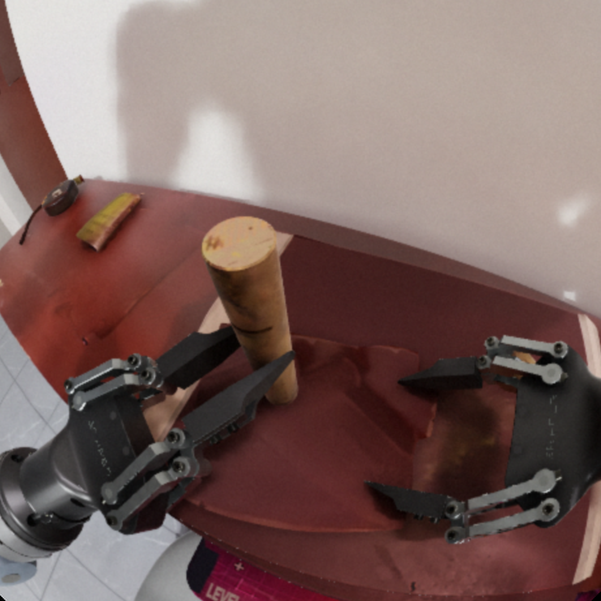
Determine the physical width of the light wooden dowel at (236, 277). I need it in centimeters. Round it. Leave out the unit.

2

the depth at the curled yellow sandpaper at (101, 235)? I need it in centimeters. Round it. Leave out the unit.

31

